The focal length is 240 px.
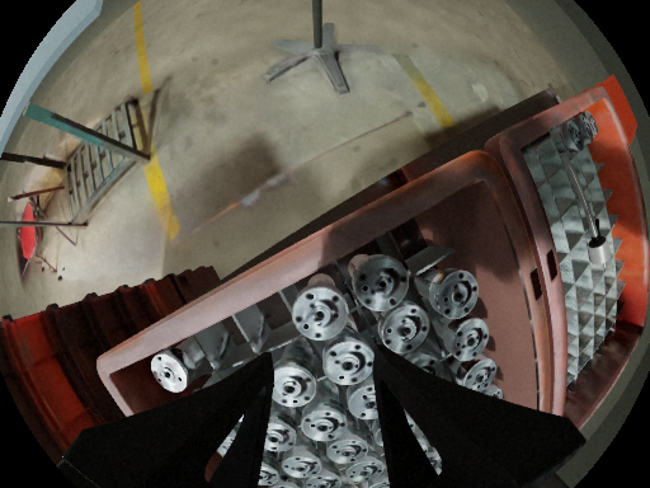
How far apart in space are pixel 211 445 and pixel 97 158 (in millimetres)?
1873

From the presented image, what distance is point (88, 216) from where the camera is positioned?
3.436 ft

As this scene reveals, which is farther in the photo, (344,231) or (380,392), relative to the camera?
(344,231)

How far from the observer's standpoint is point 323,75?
1.05 meters

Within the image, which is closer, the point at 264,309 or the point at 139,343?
the point at 139,343

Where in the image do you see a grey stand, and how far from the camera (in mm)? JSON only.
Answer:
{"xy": [326, 55], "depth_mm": 990}

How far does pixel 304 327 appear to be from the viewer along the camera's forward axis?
0.14 m

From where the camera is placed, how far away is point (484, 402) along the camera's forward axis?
33 mm

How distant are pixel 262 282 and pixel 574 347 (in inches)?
15.87

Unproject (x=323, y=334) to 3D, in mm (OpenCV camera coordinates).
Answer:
(-1, 58, 146)

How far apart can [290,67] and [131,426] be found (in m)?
1.38

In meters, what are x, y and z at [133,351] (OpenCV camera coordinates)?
(-0.125, 0.070, 0.111)

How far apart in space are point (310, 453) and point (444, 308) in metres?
0.17

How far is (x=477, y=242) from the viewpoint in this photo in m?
0.14

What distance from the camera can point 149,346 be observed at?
11.1cm

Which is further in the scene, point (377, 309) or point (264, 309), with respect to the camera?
point (264, 309)

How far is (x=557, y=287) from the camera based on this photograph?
113 millimetres

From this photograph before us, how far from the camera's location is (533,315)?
0.367 feet
